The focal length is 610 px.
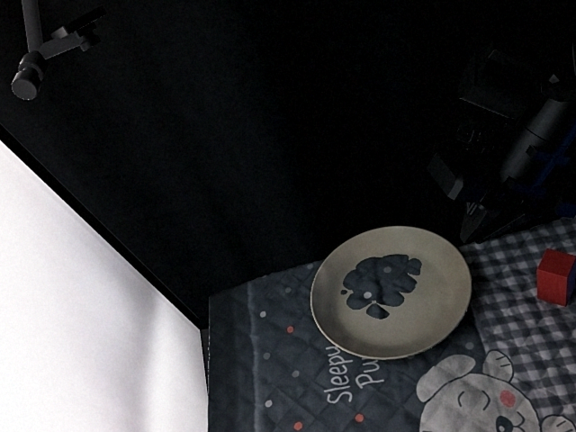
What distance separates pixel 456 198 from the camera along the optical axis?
634 mm

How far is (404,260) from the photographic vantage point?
0.795m

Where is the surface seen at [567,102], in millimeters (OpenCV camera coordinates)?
(275, -112, 603)

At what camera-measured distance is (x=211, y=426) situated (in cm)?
71.8

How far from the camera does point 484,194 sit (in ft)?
2.107

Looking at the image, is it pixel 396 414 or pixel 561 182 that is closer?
pixel 396 414

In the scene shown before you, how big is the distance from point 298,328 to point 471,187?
0.287m

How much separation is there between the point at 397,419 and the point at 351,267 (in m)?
0.217

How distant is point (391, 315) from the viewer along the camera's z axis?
74.7cm

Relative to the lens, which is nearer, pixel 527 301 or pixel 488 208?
pixel 488 208

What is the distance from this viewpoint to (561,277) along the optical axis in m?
0.657

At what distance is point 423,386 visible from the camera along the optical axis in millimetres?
677

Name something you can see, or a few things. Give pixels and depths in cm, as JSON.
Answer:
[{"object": "red block", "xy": [562, 280], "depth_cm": 65.9}, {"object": "cream plate", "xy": [406, 327], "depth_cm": 73.0}]

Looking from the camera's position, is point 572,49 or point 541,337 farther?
point 541,337

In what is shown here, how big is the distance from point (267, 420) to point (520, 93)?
45.0 centimetres

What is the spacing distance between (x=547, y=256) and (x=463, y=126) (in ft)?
0.566

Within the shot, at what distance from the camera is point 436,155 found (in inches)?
26.09

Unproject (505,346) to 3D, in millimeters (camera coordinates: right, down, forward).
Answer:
(242, 145, 682)
